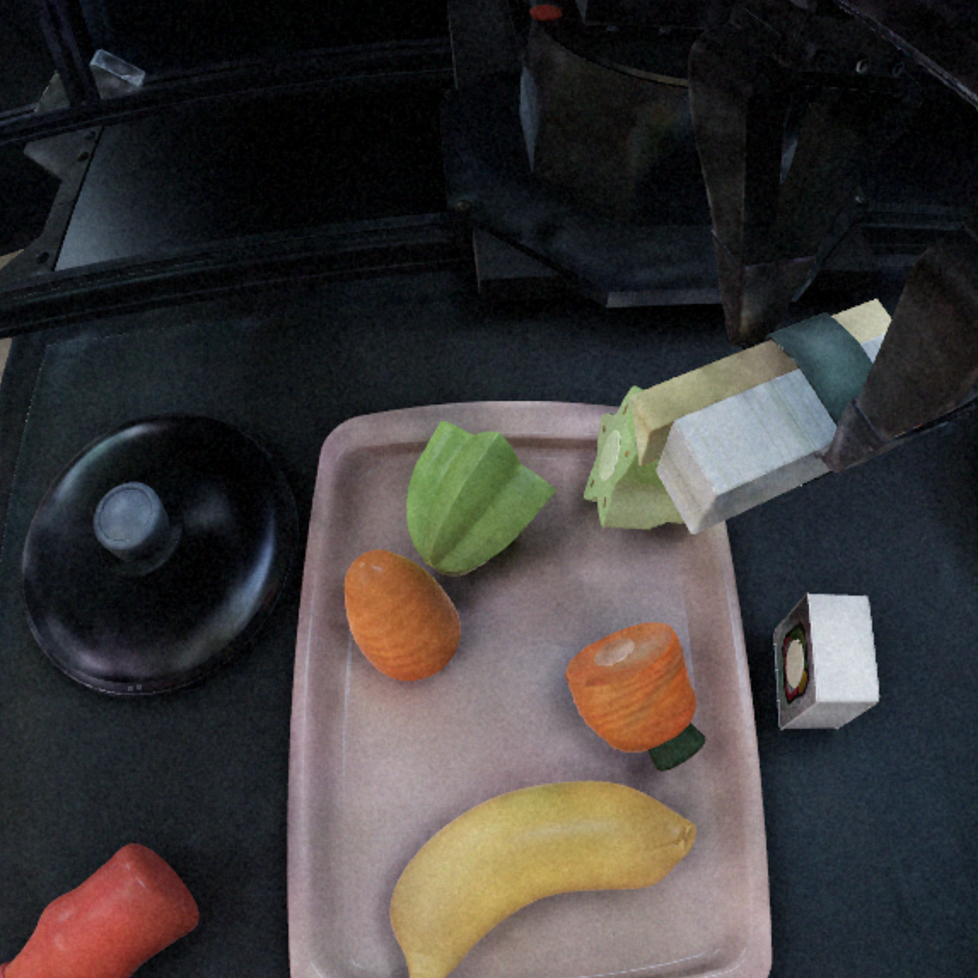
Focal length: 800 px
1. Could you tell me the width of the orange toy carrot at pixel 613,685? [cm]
Approximately 3.5 cm.
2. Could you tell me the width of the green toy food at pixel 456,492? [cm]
Approximately 4.6 cm.
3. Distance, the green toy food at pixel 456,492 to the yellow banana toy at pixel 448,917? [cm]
12.8 cm or so.
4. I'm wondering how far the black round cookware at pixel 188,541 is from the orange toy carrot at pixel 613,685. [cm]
It's about 15.6 cm.
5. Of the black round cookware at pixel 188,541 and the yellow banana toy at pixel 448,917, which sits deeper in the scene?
The black round cookware, by depth.
